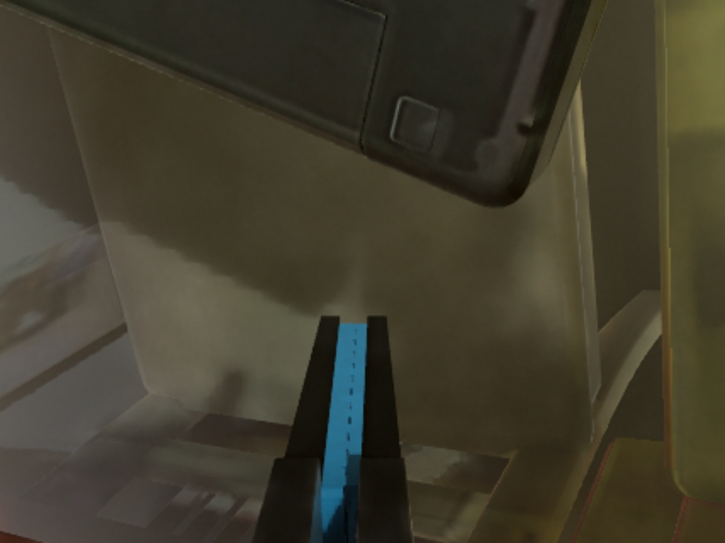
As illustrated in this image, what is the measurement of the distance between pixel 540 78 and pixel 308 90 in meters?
0.062

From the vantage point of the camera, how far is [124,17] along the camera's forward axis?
0.764ft

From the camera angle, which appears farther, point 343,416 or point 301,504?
point 343,416

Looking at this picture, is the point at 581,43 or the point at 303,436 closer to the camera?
the point at 303,436

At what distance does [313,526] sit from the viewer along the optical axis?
96mm

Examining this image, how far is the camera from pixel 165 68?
0.772 ft

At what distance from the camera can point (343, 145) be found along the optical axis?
8.63 inches

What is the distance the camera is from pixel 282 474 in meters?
0.102

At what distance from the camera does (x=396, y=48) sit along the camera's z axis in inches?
7.77

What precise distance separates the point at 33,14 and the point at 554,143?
0.163m

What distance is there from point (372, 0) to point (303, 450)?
4.78 inches

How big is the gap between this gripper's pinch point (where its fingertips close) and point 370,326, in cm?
1.0

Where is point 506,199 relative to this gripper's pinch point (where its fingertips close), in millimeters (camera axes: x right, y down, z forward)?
(38, -35, 48)

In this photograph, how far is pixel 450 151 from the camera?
7.91 inches

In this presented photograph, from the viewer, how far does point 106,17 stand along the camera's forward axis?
23.6 centimetres

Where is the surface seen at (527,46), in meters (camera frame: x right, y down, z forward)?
(0.037, -0.051, 0.182)

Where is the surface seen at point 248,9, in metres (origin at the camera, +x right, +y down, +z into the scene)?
(-0.030, -0.068, 0.213)

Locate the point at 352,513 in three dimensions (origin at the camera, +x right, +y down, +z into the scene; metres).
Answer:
(-0.001, 0.032, 0.109)

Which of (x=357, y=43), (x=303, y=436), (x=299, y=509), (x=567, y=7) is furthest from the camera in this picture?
(x=357, y=43)

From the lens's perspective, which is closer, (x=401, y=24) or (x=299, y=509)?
(x=299, y=509)

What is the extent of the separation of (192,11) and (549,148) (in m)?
0.102

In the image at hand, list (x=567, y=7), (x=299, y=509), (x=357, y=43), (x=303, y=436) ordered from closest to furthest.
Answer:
(x=299, y=509) → (x=303, y=436) → (x=567, y=7) → (x=357, y=43)

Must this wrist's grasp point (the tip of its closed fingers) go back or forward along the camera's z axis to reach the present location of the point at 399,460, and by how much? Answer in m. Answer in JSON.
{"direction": "back", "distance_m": 0.051}

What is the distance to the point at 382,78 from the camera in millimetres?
202

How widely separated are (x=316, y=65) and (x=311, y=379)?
0.104 meters

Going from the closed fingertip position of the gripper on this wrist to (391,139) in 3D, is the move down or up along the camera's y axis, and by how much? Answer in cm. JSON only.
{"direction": "up", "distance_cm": 5.0}
